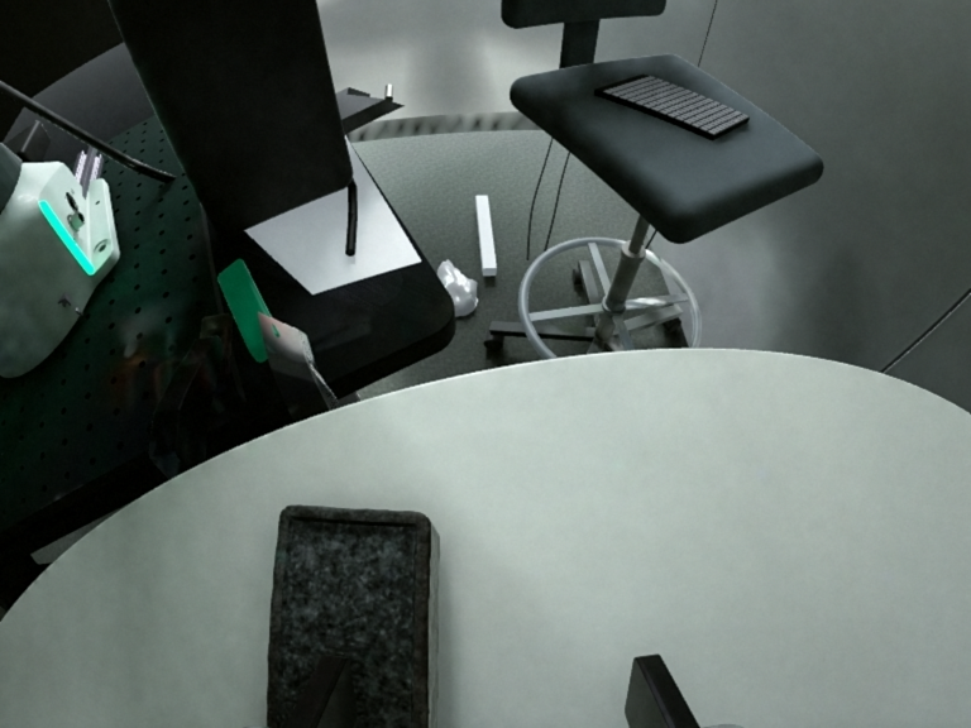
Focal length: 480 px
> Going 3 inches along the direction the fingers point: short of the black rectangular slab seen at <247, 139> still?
Yes
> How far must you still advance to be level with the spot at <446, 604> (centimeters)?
~4.0 centimeters
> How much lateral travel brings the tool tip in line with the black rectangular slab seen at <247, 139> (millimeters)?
158 millimeters left
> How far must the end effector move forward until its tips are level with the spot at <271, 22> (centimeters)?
~10.9 centimeters
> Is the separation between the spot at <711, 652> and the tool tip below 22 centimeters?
Yes
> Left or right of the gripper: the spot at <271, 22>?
Left
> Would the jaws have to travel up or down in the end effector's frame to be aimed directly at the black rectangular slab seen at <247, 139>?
Up
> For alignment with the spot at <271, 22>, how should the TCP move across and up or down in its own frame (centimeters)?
12.6 centimeters left, 27.7 centimeters up
